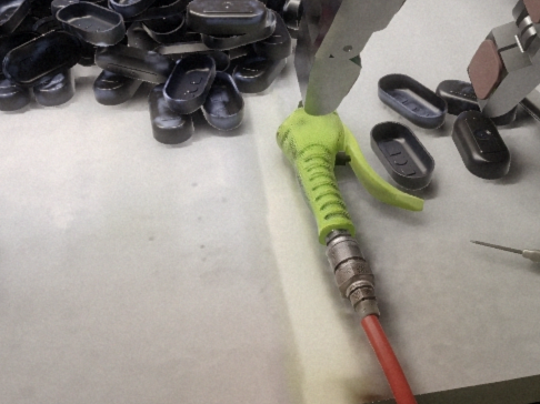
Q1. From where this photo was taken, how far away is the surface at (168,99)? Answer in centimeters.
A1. 47.6 centimetres.

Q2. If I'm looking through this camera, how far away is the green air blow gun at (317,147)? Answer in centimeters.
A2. 43.5 centimetres.

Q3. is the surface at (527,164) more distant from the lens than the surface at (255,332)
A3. Yes.

